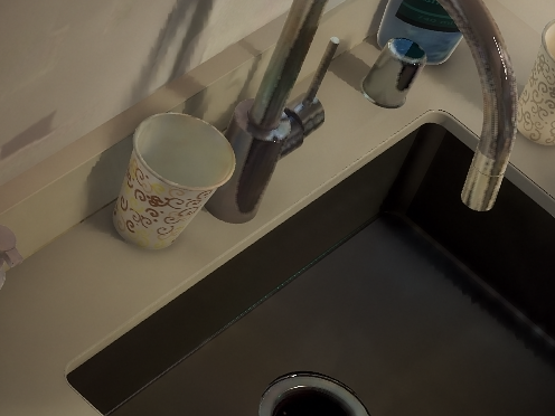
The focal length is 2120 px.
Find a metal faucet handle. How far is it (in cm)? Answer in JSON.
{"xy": [307, 106], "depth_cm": 197.4}
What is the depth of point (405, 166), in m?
2.210
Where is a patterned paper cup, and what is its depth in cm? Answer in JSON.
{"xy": [157, 169], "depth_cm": 191.5}
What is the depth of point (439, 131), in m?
2.174
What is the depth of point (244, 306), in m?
2.098
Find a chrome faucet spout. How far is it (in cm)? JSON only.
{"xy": [487, 46], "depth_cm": 168.3}
